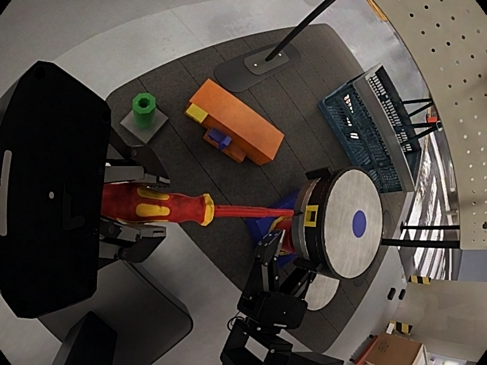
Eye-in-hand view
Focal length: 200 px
required jaw opening for the orange block (inches)	3
max dimension of the orange block (inches)	6
